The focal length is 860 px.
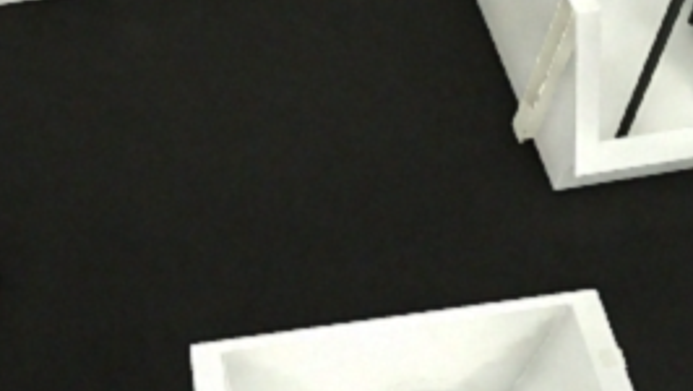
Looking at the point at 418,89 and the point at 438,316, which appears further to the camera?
the point at 418,89

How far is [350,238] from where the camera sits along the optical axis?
460 mm

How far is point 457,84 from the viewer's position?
0.519 meters

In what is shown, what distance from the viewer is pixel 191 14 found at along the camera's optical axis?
1.758ft

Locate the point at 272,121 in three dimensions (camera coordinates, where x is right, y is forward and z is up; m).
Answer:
(-0.043, 0.497, 0.043)

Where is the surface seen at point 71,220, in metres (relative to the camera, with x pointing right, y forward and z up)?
(-0.149, 0.454, -0.013)

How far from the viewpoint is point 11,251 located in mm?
441

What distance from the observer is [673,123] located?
0.509 meters

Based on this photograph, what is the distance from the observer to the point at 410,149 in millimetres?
493

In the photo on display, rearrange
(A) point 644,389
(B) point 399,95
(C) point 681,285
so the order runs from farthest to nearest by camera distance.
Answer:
(B) point 399,95 → (C) point 681,285 → (A) point 644,389

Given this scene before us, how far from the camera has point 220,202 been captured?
466mm

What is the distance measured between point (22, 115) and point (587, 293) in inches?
13.02

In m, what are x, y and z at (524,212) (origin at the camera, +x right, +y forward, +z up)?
(0.095, 0.476, -0.010)

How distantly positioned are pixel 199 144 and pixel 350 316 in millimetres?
134

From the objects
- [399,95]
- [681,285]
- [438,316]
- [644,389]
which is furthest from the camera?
[399,95]

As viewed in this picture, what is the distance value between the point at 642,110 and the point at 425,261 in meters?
0.160

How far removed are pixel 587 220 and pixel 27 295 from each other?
29.9cm

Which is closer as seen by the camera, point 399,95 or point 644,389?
point 644,389

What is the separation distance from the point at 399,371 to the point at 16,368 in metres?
0.193

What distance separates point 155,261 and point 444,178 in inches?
6.49

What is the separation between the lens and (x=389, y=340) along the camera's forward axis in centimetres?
32.3

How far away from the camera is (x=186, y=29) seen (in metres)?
0.529
